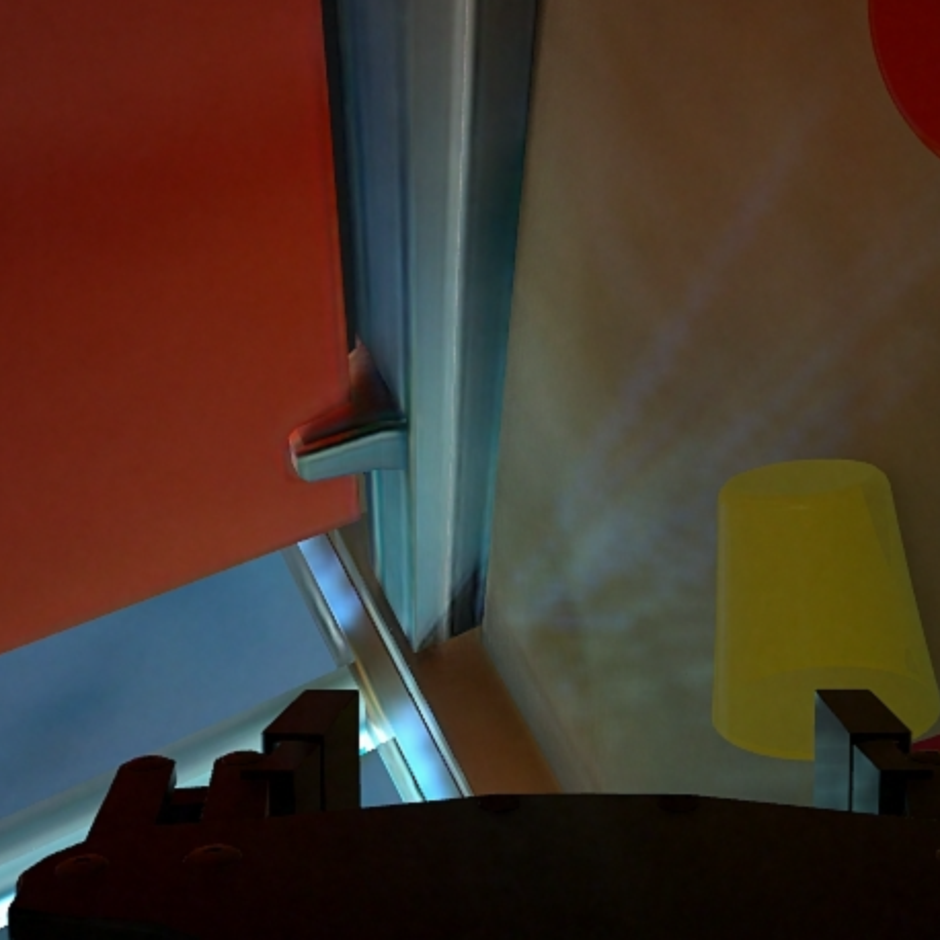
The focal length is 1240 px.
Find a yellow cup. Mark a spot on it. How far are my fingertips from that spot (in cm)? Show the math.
Where the fingertips would meet: at (588, 760), depth ≈ 16.4 cm
Yellow cup: at (809, 627), depth ≈ 37.8 cm
Forward = object depth − fingertip depth = 37.8 − 16.4 = 21.4 cm
Right of the fingertips ≈ 6.7 cm
Down from the fingertips ≈ 1.3 cm
Total distance = √(forward² + right² + down²) = √(21.4² + 6.7² + 1.3²) = 22.5 cm
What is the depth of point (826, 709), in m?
0.158
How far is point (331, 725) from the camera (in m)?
0.149
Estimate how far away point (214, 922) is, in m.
0.087
